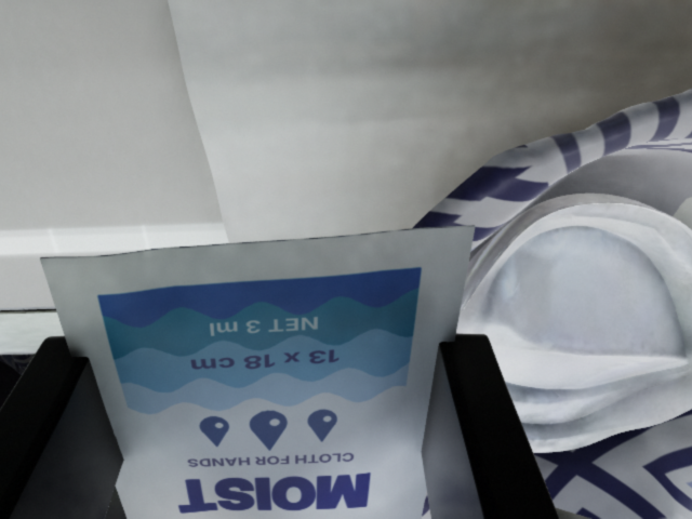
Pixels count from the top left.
* **the surface at (x=435, y=390) distance from viewpoint:** 7.5 cm
* **the surface at (x=526, y=387) distance from lens:** 19.2 cm
* **the surface at (x=225, y=354) depth from viewpoint:** 6.9 cm
* **the surface at (x=616, y=306) z distance from camera:** 16.1 cm
* **the surface at (x=443, y=177) depth (from camera):** 15.6 cm
* **depth reading for the surface at (x=311, y=141):** 14.9 cm
* **line length the surface at (x=17, y=258) to the surface at (x=435, y=390):** 14.6 cm
* **the surface at (x=17, y=258) camera range:** 16.8 cm
